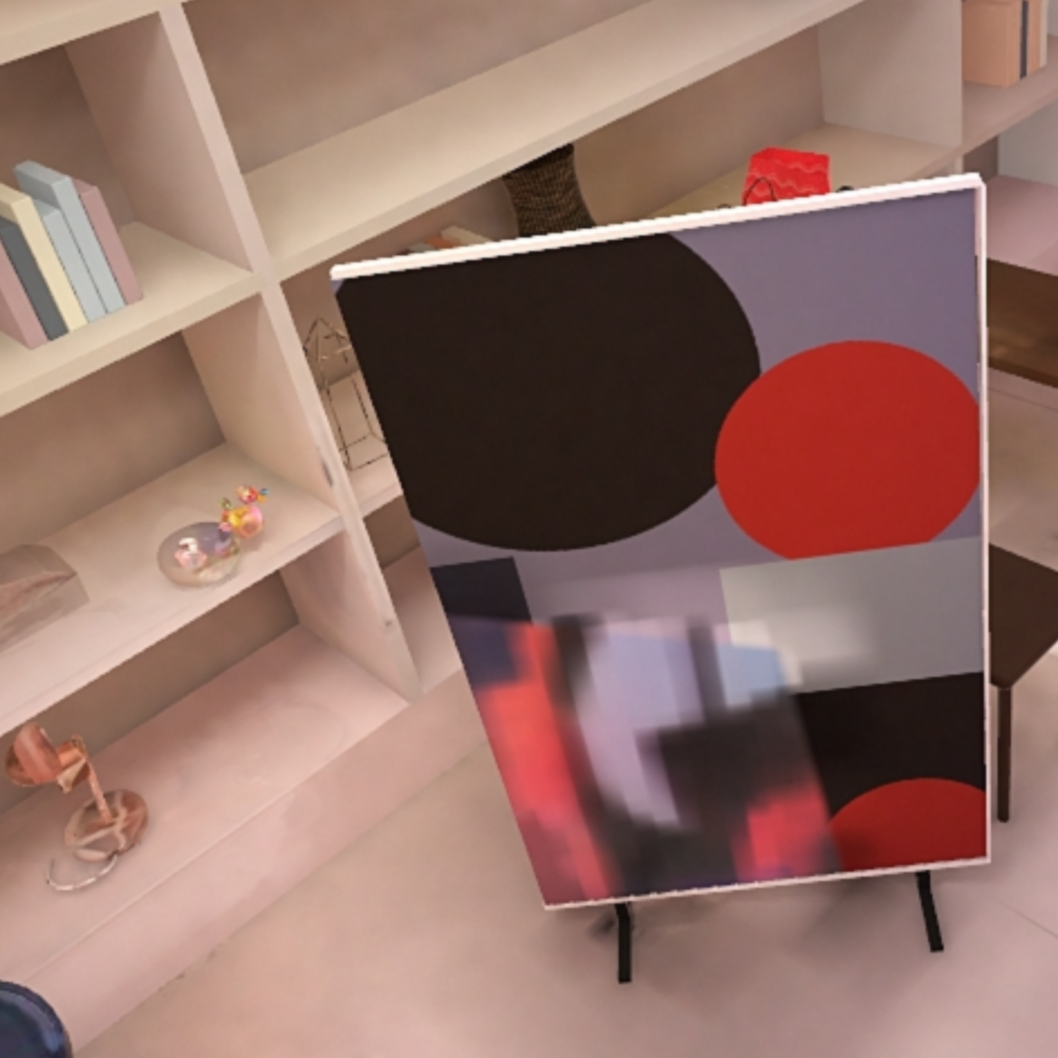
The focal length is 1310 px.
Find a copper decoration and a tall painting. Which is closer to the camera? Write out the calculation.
Copper decoration: pixel (99, 821), depth ≈ 277.3 cm
Tall painting: pixel (653, 695), depth ≈ 232.0 cm
Depths: 232.0 < 277.3
Answer: tall painting
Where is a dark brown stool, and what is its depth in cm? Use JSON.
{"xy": [1023, 592], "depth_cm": 267.1}
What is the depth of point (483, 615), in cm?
220.0
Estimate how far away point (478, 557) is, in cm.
212.6
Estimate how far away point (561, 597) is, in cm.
218.0
